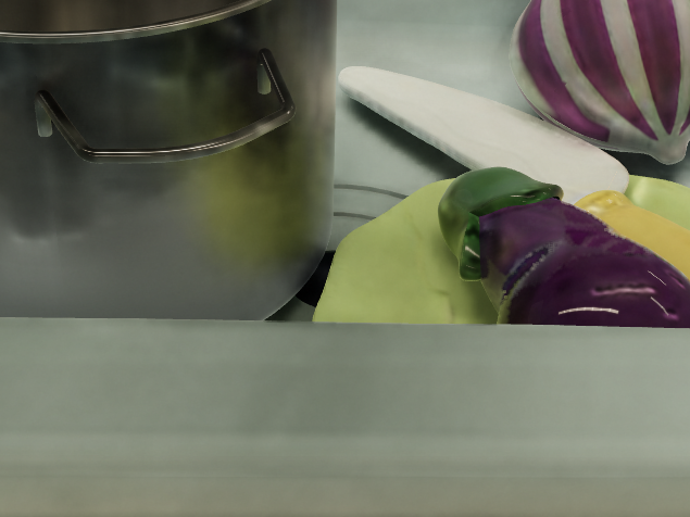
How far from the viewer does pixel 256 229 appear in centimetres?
26.7

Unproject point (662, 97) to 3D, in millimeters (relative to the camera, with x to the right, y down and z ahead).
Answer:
(67, -34, 307)

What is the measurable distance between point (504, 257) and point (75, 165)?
0.077m

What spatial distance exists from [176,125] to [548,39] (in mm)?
101

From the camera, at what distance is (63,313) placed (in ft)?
0.858

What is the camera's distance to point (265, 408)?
178 millimetres

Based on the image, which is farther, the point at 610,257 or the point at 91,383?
the point at 610,257

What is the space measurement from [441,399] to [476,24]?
189 mm

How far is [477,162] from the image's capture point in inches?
12.23

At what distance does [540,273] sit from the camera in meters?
0.243

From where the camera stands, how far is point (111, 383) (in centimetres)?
18.1

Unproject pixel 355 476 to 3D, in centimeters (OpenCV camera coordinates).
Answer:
(0.1, 2.6, 17.5)

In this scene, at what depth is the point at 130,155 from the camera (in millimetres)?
220

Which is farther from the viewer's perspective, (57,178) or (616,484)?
(57,178)

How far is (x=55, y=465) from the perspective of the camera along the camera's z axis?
0.571 ft

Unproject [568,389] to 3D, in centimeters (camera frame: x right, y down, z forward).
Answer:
(2.8, 1.6, 18.1)

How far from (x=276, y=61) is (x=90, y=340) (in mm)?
78

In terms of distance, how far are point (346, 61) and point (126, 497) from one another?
0.642 ft

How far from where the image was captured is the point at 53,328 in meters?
0.189
